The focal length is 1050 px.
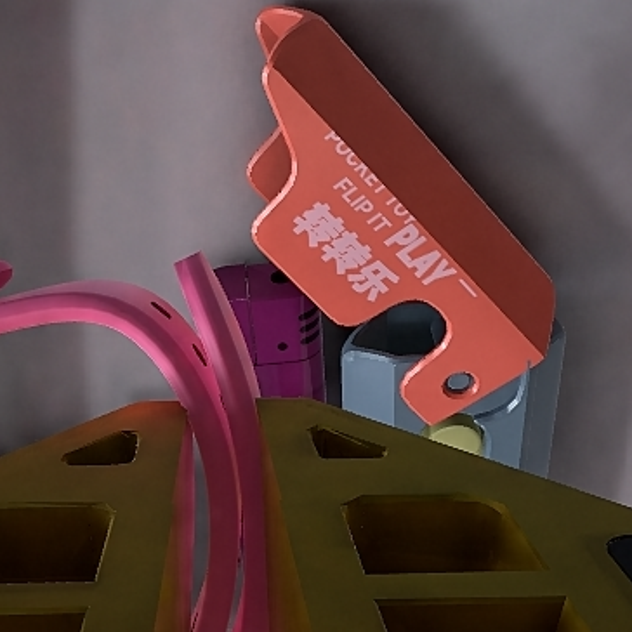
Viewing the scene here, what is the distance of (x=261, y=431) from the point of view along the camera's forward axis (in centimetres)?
8.7

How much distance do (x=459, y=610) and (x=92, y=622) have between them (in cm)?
2.1

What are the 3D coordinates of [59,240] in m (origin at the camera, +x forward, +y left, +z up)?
(0.172, 0.043, 0.013)

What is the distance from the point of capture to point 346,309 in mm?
162

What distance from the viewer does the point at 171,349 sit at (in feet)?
0.288

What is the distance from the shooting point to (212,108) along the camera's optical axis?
160 mm

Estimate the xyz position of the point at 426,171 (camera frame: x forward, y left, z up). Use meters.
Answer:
(0.154, -0.016, 0.021)

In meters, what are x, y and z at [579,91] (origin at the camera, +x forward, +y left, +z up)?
(0.165, -0.040, 0.035)

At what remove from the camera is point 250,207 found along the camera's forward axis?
0.564ft

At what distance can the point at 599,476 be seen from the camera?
0.220 m

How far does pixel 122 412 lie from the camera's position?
8.8cm

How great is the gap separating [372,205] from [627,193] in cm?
5.1

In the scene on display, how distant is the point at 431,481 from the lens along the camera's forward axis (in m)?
0.076

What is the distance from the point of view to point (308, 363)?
18.1 cm
